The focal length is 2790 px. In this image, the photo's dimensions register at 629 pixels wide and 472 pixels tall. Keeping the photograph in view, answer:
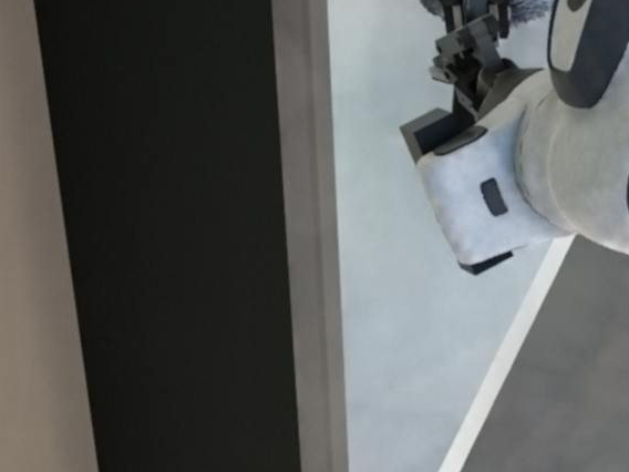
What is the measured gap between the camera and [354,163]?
191.2 cm

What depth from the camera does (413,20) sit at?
6.628ft

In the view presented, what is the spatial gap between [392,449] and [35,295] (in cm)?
71.5

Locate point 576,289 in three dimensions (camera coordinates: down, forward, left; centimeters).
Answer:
(5.9, 305.4, -28.7)

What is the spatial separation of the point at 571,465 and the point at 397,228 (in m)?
1.056

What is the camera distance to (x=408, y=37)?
200.7 centimetres

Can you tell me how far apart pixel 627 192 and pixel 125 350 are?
0.390 meters

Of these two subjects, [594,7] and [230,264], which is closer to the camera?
[230,264]

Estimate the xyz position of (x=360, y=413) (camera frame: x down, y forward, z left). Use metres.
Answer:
(0.111, 1.745, -0.029)

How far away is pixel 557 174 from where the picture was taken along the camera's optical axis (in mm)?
1448

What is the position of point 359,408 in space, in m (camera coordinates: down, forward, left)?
(0.108, 1.749, -0.028)

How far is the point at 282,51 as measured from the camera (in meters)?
0.945

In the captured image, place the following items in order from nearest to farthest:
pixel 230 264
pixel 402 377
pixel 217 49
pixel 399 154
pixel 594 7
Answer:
1. pixel 217 49
2. pixel 230 264
3. pixel 594 7
4. pixel 402 377
5. pixel 399 154

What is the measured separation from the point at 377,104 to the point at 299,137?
97.4cm

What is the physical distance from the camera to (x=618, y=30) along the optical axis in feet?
4.622

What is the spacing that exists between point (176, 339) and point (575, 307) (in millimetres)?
2002

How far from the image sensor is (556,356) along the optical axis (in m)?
2.983

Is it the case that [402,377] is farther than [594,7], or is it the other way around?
[402,377]

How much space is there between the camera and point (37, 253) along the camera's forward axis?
102.4cm

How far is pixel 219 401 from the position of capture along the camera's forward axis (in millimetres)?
1076

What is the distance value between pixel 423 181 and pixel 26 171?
1.799 feet

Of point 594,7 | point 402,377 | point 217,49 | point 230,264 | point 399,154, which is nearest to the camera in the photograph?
point 217,49

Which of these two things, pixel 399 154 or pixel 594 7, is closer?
pixel 594 7
